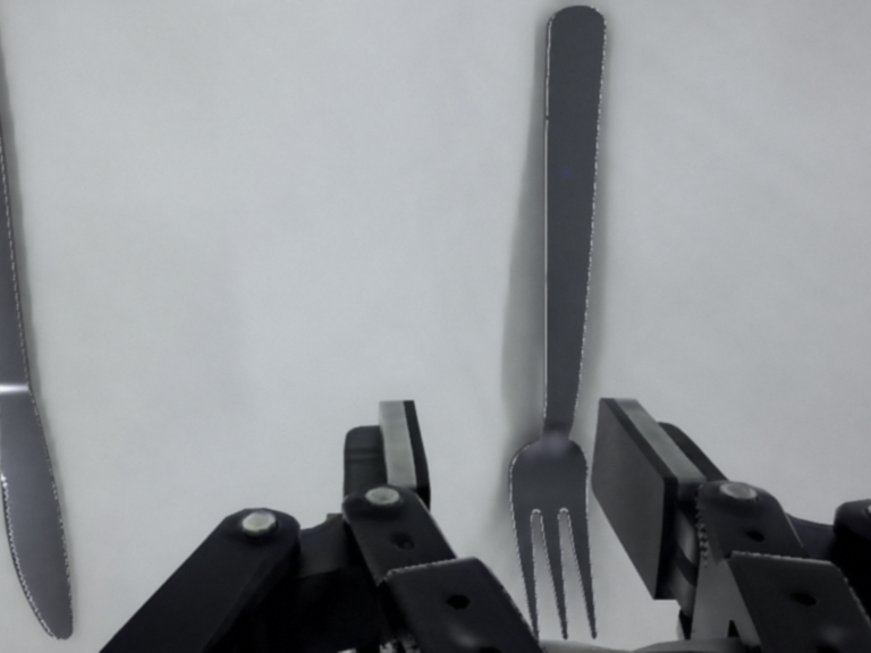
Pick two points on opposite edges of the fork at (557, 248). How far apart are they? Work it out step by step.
Physical span: about 17.4 cm
Endpoints: (552, 587), (561, 9)
Span in the image = sqrt((561 - 552)^2 + (587 - 9)^2) = 578 px
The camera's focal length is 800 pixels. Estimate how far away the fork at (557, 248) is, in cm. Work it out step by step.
Distance = focal length * physical span / span in the image = 800 * 17.4 / 578 = 24.1 cm
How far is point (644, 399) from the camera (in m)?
0.257
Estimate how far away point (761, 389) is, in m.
0.258
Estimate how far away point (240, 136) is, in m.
0.229
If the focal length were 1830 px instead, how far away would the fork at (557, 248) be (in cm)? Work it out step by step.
Distance = focal length * physical span / span in the image = 1830 * 17.4 / 578 = 55.1 cm
